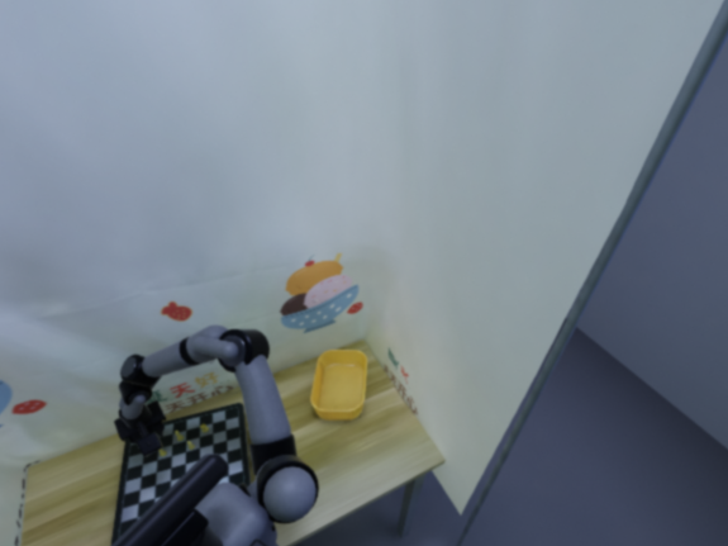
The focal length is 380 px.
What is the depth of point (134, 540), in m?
0.407
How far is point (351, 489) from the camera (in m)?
1.044
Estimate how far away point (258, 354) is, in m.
0.767
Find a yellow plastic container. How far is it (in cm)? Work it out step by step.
Pixel: (341, 374)
Edge pixels: (312, 382), (365, 387)
Size in pixels = √((365 − 312)² + (387 − 382)²) = 53 px
Physical size ≈ 17.9 cm
Depth = focal length × physical size / size in pixels = 380 × 17.9 / 53 = 128.3 cm
